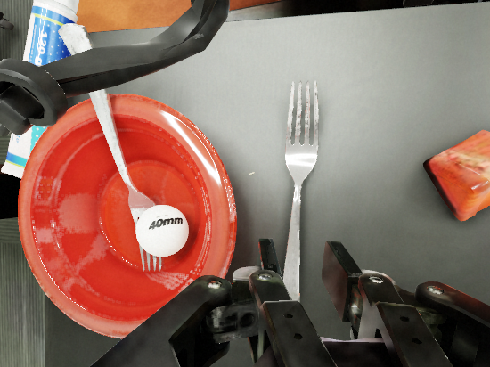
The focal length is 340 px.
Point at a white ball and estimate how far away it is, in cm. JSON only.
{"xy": [158, 232], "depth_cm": 24.5}
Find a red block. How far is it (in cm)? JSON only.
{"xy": [455, 179], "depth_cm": 20.8}
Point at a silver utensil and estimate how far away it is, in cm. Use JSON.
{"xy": [296, 160], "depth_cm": 26.2}
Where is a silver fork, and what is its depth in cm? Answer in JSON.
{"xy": [145, 202], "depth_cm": 27.6}
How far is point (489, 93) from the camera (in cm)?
22.8
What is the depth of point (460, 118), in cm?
23.3
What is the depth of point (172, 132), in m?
0.23
